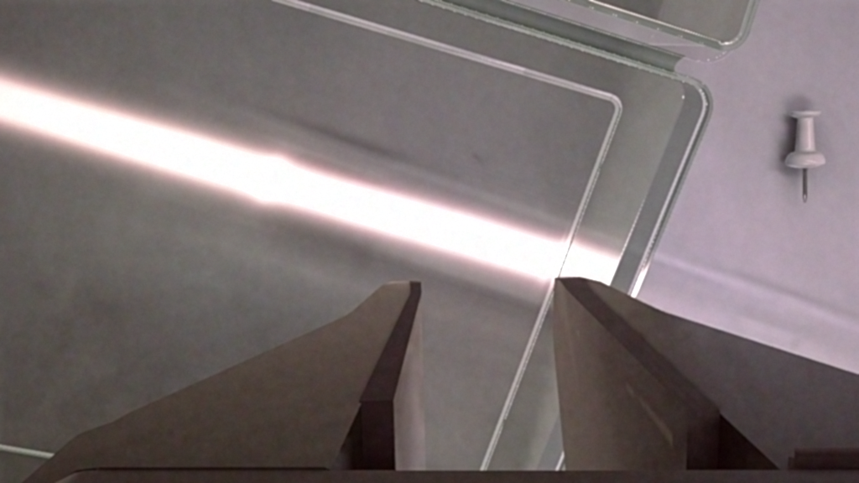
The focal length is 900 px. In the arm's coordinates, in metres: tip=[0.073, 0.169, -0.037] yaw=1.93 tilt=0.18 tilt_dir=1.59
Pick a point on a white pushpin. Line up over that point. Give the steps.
White pushpin: at (798, 158)
Where the gripper would land: (432, 277)
Error right in the picture ≈ 0.089 m
Error up in the picture ≈ 0.023 m
Picture right, in the arm's axes = (cos(yaw), sin(yaw)) = (cos(1.93), sin(1.93)) = (-0.352, 0.936)
Picture up, in the arm's axes = (-sin(yaw), cos(yaw)) = (-0.936, -0.352)
Move = error right * picture right + error up * picture up = 0.089 * (-0.352, 0.936) + 0.023 * (-0.936, -0.352) = (-0.053, 0.075) m
Goal = tip + move = (0.073, 0.169) + (-0.053, 0.075) = (0.020, 0.244) m
Length of the move = sqrt((-0.053)^2 + 0.075^2) = 0.092 m
Lined up to begin with (within 0.02 m)? 0.092 >= 0.02, so no
